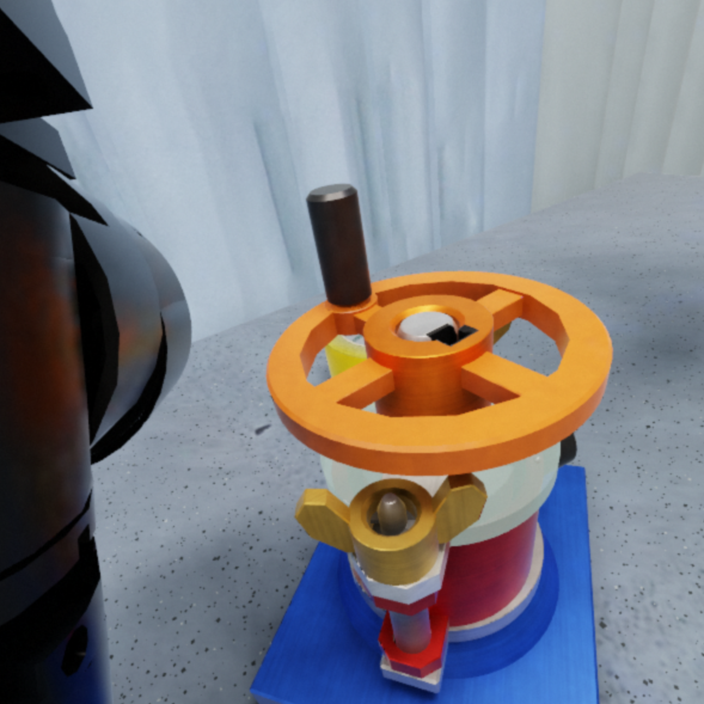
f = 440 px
Query: Which of the point at x=359, y=187 and the nut at x=342, y=530 is at the greater distance from the camera?
Result: The point at x=359, y=187.
Query: How far into the scene is the wheel at x=411, y=386, counting from the camera (millimetres)?
Result: 118 mm.
Query: In this picture, how far from the camera is the point at x=313, y=219 (millimetres)?
Result: 140 mm.
Query: In three-dimensional space, how far apart are the wheel at x=411, y=386 and the point at x=647, y=409 (millimetres)?
Result: 242 mm.
